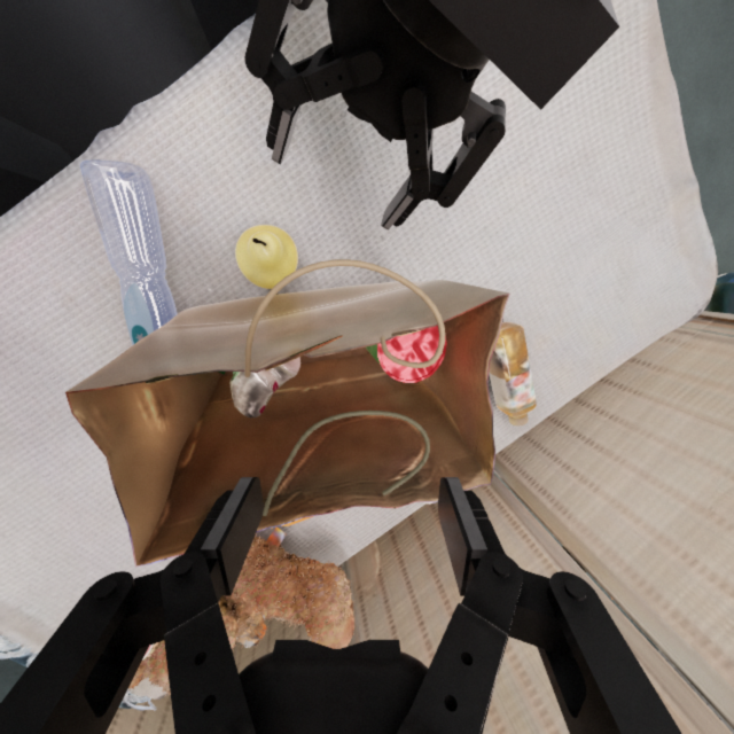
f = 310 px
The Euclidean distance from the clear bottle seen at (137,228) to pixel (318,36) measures 30.7 centimeters.
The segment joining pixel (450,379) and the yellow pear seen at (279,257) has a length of 23.6 centimeters.
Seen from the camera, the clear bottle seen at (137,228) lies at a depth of 34.0 centimeters.
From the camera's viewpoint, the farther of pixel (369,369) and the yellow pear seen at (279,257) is pixel (369,369).
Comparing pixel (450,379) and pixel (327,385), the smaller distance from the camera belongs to pixel (450,379).
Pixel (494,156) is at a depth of 44.1 centimeters.
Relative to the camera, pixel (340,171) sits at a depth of 41.0 centimeters.
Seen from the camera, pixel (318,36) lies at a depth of 36.4 centimeters.
